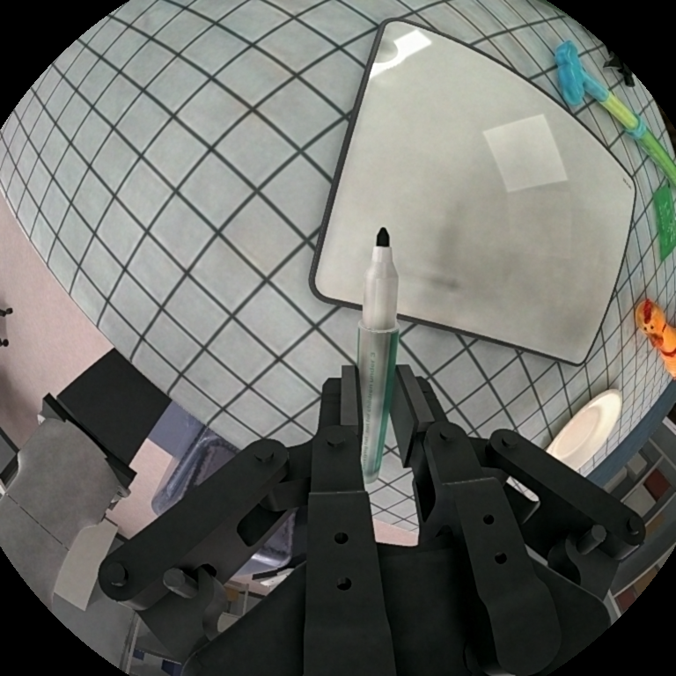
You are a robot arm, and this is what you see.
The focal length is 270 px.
**Question:** Based on the wrist camera, what up or down move of the end effector aligns it with the white plate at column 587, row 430? I need it in metres. No need to be exact.
**Answer:** 0.18 down

**Question:** Work out how far left or right the whiteboard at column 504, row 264 is from the claw. I need it in metres. No need to be exact.
**Answer:** 0.11 to the right

**Question:** What left-right and up-down translation of the end effector aligns it with the orange rubber chicken, leaving depth alone? I need it in metres. No need to be exact.
**Answer:** 0.34 to the right; 0.02 up

